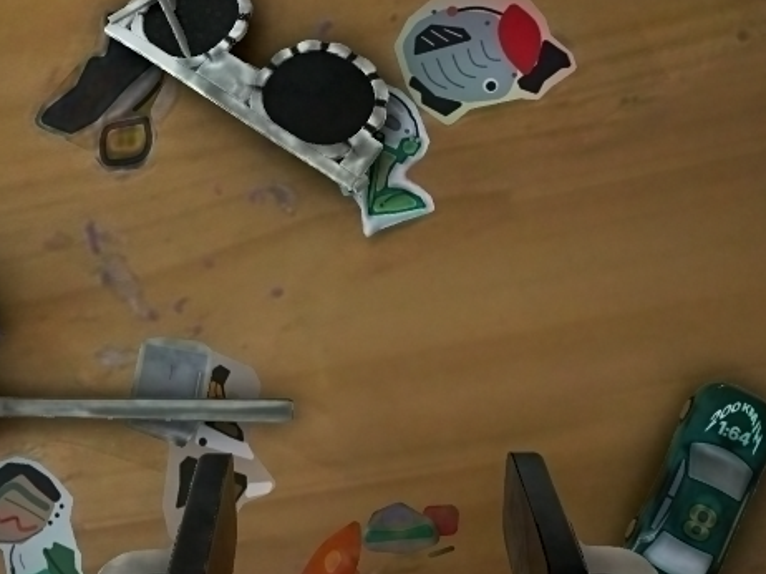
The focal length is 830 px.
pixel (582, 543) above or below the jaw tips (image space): below
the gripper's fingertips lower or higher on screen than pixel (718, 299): lower
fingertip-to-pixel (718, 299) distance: 6.3 inches
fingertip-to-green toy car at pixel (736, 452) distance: 5.6 inches
